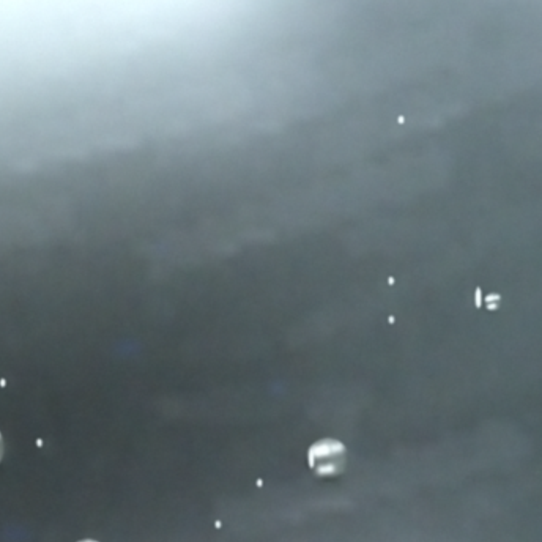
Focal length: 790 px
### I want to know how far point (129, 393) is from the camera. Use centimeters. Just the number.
10.5

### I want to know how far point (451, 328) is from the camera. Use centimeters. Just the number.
10.9

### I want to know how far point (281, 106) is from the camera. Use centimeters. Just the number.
10.9

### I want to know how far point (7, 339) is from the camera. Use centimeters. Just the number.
10.4

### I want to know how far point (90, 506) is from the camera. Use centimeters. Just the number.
10.3

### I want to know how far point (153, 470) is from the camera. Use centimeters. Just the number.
10.4

